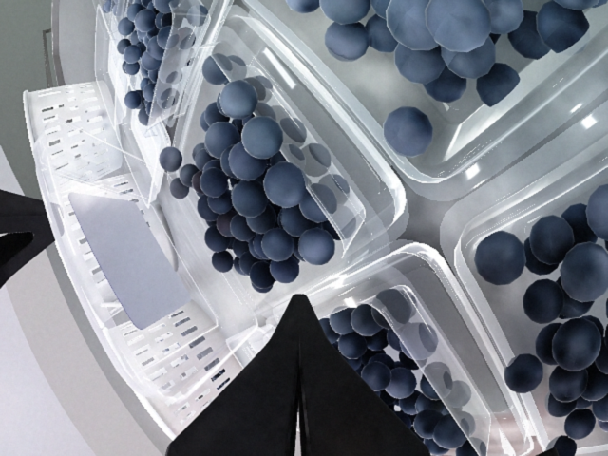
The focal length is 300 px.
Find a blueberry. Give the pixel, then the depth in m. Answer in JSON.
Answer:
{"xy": [398, 382], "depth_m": 0.106}

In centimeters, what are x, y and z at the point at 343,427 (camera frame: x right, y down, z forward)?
(0.7, 3.4, 4.4)

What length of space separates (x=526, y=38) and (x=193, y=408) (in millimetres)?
382

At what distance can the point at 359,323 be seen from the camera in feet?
0.360

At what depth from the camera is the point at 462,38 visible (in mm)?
41

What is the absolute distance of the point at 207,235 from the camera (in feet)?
0.497

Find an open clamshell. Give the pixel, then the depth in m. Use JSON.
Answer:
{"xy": [350, 289], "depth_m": 0.111}

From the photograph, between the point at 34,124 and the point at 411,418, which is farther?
the point at 34,124

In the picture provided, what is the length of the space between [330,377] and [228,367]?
1.014 feet

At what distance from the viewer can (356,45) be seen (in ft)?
0.243

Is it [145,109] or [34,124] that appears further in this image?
[34,124]

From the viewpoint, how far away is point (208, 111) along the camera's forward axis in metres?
0.124

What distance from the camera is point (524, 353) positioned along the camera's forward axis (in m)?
0.067

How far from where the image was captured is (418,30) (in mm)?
48

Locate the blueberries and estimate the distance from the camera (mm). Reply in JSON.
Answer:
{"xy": [255, 141], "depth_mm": 84}

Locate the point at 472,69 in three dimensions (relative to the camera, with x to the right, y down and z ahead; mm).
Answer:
(37, -34, 53)

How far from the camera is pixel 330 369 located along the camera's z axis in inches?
2.45

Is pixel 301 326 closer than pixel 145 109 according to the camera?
Yes

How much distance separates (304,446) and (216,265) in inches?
4.17

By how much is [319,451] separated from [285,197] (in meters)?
0.069
